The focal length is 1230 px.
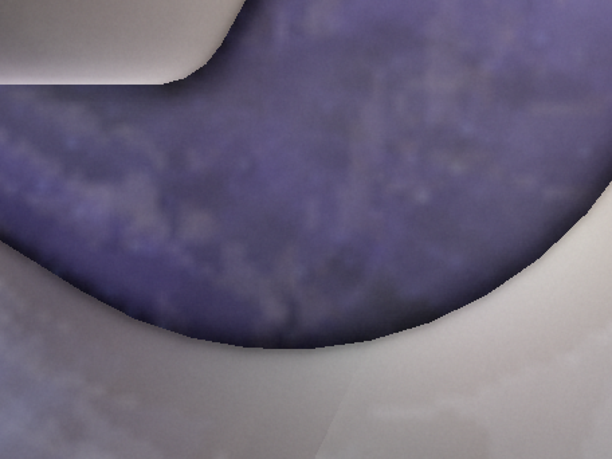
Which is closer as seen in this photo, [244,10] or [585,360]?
[585,360]

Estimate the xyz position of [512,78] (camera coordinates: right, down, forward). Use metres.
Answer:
(0.020, -0.014, 0.119)

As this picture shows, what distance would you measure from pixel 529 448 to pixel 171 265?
68 mm

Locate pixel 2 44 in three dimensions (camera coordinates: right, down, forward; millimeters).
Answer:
(-18, -11, 71)

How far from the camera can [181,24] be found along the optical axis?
105 millimetres

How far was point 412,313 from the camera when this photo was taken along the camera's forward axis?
12.3cm

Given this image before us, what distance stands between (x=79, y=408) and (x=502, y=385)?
0.035 m

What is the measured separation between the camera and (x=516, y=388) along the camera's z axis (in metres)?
0.078

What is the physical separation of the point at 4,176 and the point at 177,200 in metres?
0.019

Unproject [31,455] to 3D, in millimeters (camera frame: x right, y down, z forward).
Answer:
(-19, 16, 85)

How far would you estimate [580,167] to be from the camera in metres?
0.119

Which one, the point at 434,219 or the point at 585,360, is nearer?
the point at 585,360

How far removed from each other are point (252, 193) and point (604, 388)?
0.212 feet

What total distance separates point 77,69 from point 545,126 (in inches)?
1.96

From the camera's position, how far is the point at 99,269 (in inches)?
5.02

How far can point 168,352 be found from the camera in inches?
4.70

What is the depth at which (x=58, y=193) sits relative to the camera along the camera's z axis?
0.127m

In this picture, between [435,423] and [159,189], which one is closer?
[435,423]

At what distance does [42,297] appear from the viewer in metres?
0.120

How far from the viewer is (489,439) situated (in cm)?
7.1
